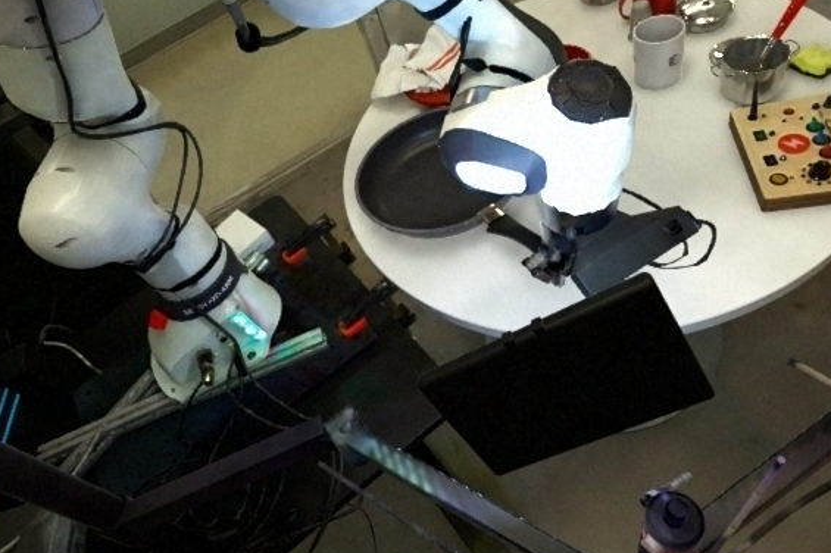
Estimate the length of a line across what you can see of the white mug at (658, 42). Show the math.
Actual size ~ 12.4 cm
Edges: (658, 16), (658, 89)
Size in the image = 89 - 16 = 73 px
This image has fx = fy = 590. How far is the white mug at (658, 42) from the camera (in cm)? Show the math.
Distance from the camera = focal length * actual size / size in the image = 590 * 12.4 / 73 = 100.2 cm
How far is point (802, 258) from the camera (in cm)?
78.1
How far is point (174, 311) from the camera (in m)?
0.811
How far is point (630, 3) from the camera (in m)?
1.233
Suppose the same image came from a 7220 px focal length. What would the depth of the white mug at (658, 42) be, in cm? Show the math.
Distance from the camera = focal length * actual size / size in the image = 7220 * 12.4 / 73 = 1226.4 cm
